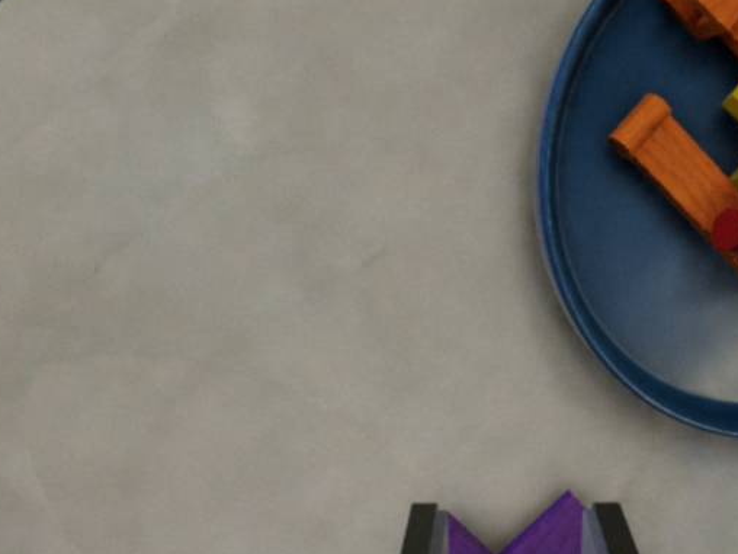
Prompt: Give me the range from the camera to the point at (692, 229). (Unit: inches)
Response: Looks like 10.1 inches.

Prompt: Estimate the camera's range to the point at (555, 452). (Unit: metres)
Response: About 0.284 metres from the camera.

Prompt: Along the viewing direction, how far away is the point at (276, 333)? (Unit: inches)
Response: About 10.9 inches from the camera.

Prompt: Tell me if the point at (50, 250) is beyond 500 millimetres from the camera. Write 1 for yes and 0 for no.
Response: 0

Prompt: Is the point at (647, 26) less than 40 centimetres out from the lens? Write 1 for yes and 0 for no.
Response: 1

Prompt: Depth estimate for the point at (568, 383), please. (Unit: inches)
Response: Looks like 11.0 inches.

